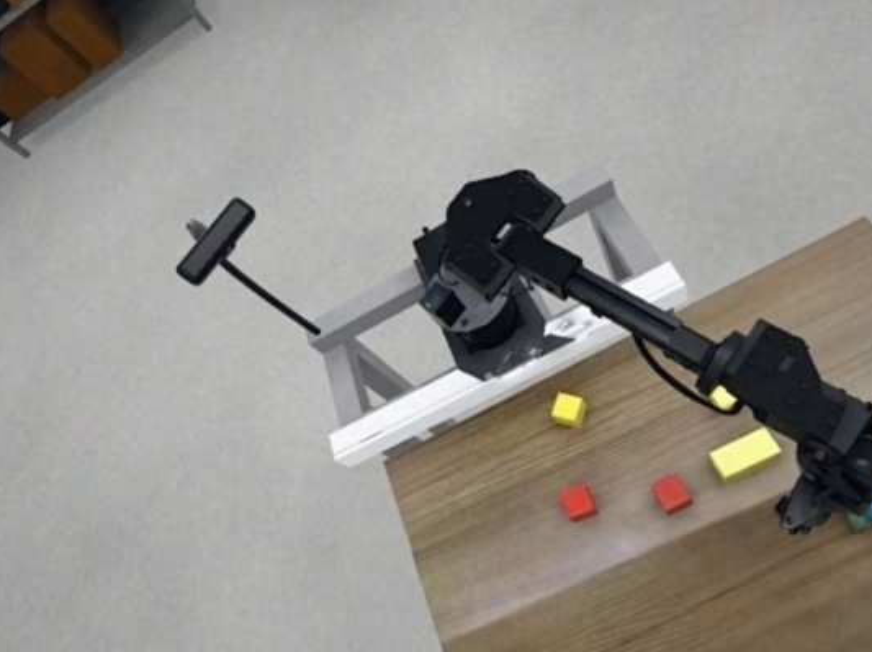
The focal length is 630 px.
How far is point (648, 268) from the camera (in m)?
0.846
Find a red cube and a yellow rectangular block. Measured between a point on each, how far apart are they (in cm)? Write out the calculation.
Red cube: pixel (676, 502), depth ≈ 63.5 cm
Yellow rectangular block: pixel (737, 463), depth ≈ 62.8 cm
Difference across the image ≈ 7.1 cm
Depth difference = 63.5 − 62.8 = 0.7 cm
Total distance = √(difference across the image² + depth difference²) = √(7.1² + 0.7²) = 7.1 cm
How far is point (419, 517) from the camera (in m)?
0.772
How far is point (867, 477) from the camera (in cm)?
39.5
